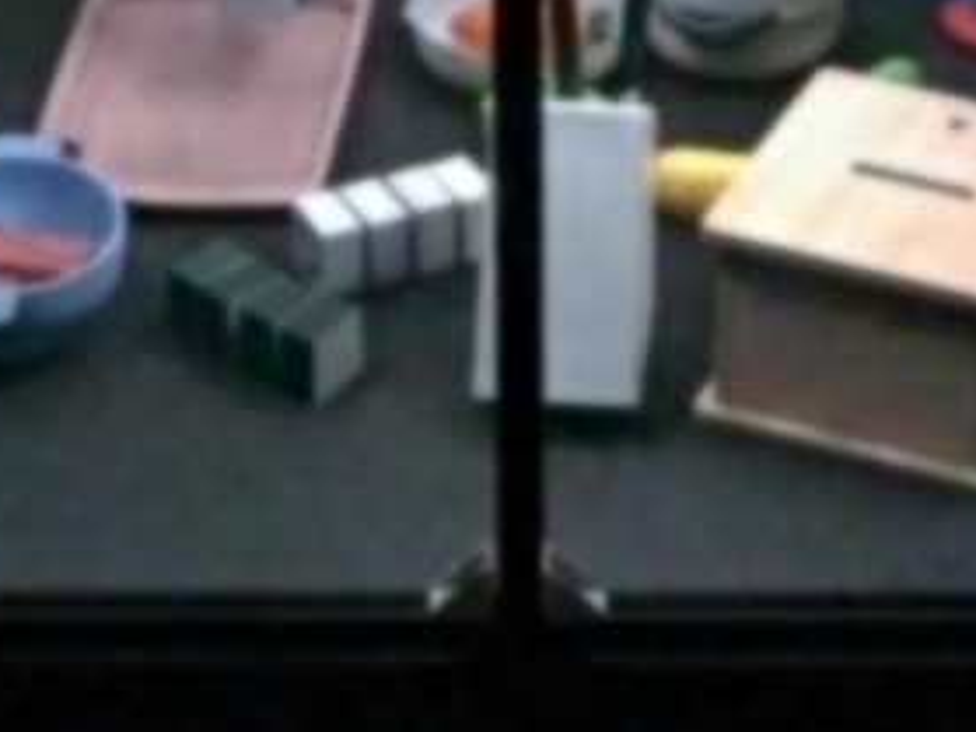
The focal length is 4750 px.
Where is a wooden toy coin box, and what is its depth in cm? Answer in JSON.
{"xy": [869, 264], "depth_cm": 208.6}
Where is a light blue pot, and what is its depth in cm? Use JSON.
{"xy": [1, 180], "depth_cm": 228.2}
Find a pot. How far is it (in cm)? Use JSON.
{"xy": [739, 22], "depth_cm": 237.6}
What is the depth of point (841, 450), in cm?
214.4
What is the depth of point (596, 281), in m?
2.15
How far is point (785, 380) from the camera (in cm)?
214.7
